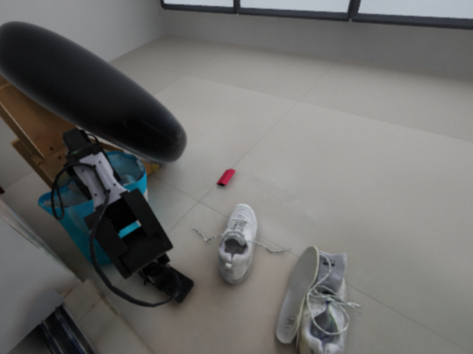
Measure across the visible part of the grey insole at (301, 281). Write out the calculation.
Real size ≈ 25.2 cm
Edges: (281, 341), (313, 246)
Apparent size = √((313 − 281)² + (341 − 246)²) = 100 px
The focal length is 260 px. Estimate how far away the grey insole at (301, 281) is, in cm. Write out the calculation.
Depth = focal length × real size / apparent size = 260 × 25.2 / 100 = 65.5 cm
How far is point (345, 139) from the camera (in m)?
1.08
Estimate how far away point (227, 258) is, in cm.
68.5
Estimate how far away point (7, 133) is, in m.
1.48
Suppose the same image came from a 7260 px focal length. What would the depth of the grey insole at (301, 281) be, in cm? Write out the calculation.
Depth = focal length × real size / apparent size = 7260 × 25.2 / 100 = 1829.5 cm
